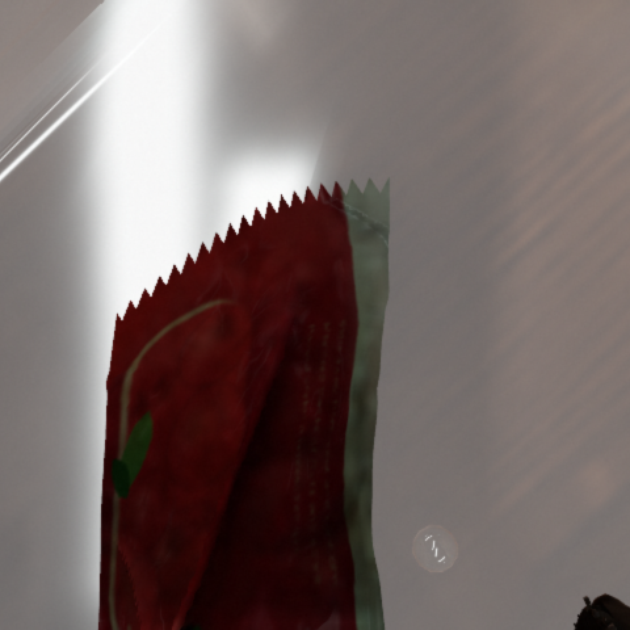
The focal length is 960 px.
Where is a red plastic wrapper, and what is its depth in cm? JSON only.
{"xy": [225, 521], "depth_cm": 11.0}
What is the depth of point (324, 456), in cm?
10.7
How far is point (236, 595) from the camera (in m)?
0.110
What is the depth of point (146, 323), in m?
0.105
